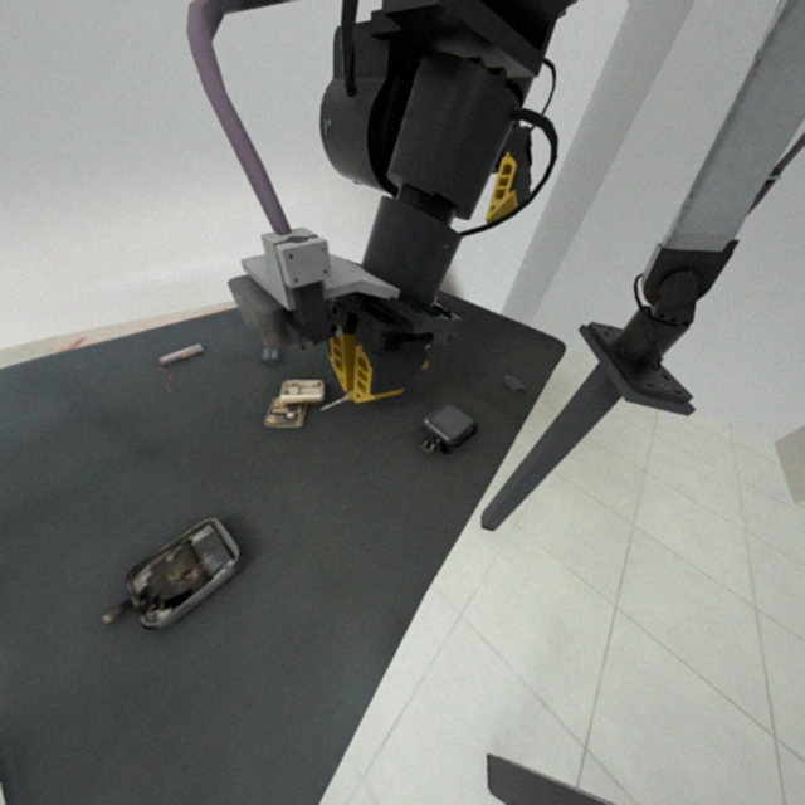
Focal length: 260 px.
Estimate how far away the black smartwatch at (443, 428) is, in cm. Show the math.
Actual size ≈ 4.1 cm
Edge pixels: (431, 413), (458, 447)
Size in the image = √((458 - 431)² + (447 - 413)²) = 43 px
Distance = focal length · actual size / size in the image = 260 · 4.1 / 43 = 24.8 cm
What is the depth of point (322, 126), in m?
0.183
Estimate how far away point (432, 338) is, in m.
0.170
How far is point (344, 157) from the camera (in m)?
0.184
